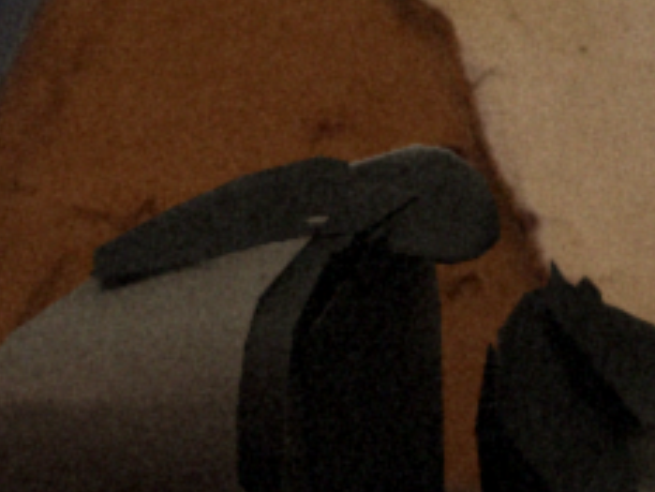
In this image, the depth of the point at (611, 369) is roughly 8.0 cm.
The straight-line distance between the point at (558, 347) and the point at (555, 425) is 1.1 cm.
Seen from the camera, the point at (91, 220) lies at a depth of 20.7 cm.
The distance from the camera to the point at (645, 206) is 16.8 cm.
